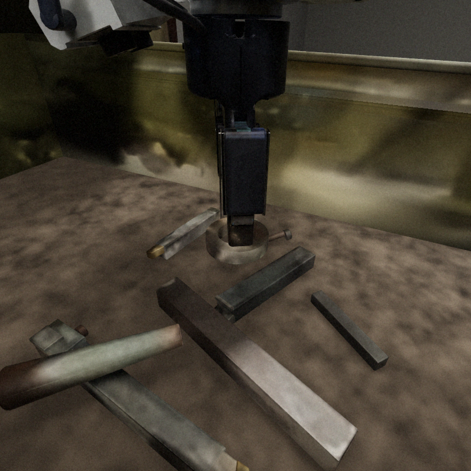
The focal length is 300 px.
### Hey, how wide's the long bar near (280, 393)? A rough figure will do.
3 cm

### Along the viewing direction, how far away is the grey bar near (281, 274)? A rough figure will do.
26 cm

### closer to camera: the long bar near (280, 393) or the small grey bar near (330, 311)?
the long bar

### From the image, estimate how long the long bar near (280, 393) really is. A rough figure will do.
16 cm

